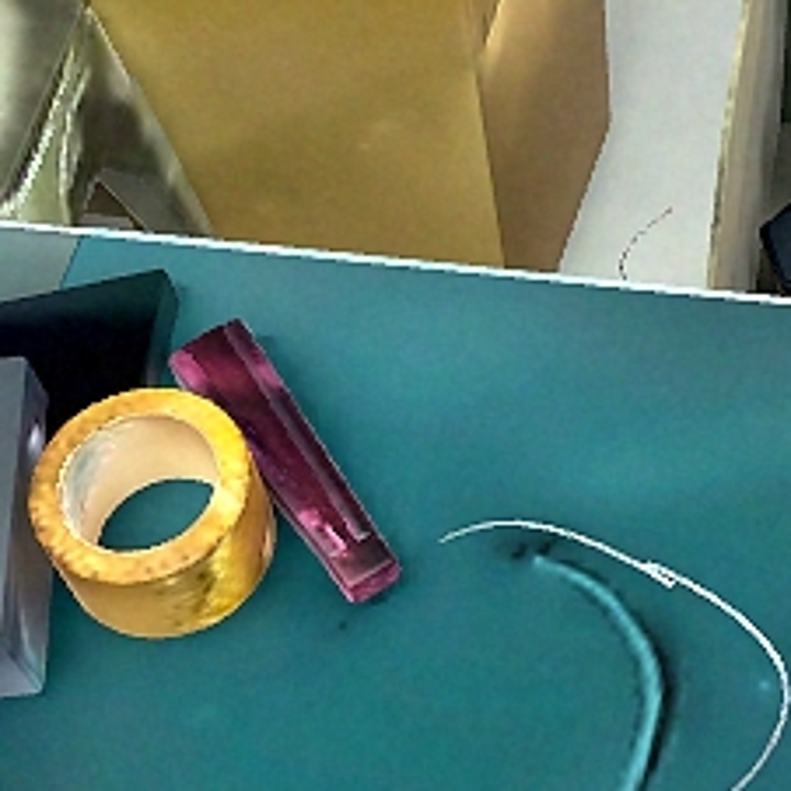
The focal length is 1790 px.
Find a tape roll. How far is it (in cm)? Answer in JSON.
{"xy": [138, 603], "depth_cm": 86.7}
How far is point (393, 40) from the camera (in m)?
1.46
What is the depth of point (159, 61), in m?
1.57
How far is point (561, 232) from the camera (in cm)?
187.0
